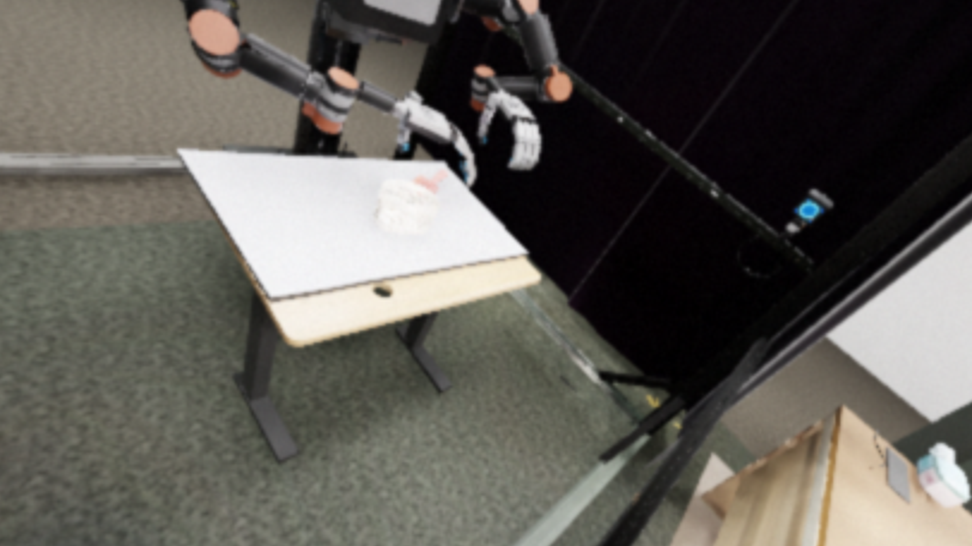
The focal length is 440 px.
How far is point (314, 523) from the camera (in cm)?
125.5
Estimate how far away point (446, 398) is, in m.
1.762
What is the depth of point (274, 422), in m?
1.369
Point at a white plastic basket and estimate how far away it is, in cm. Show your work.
Location: (401, 228)
Edge pixels: (378, 202), (435, 216)
Apparent size = √((435 - 378)² + (216 - 202)²) = 59 px
Actual size ≈ 15.0 cm
Distance = focal length × actual size / apparent size = 440 × 15.0 / 59 = 111.9 cm
